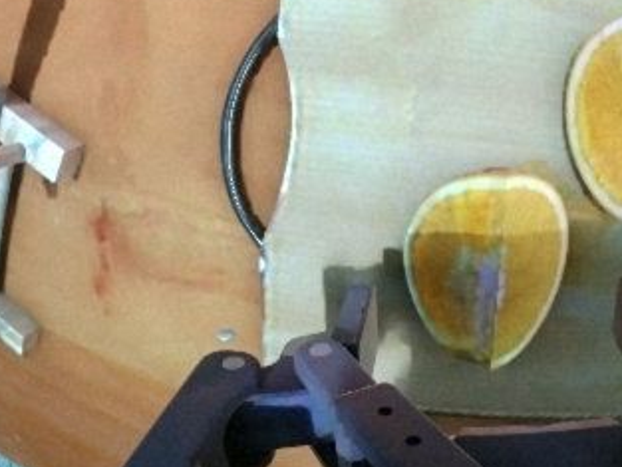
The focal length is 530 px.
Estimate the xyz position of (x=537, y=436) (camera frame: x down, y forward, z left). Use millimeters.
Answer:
(37, 83, -37)

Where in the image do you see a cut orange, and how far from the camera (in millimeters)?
(511, 273), 171 millimeters

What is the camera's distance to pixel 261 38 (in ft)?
0.670

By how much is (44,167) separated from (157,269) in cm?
7.6

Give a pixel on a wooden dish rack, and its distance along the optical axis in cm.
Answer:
[32,130], 23.7 cm

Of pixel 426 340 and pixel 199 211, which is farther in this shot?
pixel 199 211

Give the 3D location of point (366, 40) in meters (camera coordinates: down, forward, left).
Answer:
(-0.073, 0.191, -0.020)

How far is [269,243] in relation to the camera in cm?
22.8

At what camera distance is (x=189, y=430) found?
0.302 ft

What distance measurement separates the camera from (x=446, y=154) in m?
0.198

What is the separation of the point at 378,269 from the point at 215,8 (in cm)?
13.2

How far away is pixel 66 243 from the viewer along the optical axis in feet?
0.908

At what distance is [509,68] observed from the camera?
0.182m

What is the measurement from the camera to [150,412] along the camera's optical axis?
304 millimetres

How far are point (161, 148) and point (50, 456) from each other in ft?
0.886

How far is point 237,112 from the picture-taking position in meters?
0.229

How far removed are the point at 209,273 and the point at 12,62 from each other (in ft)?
0.510
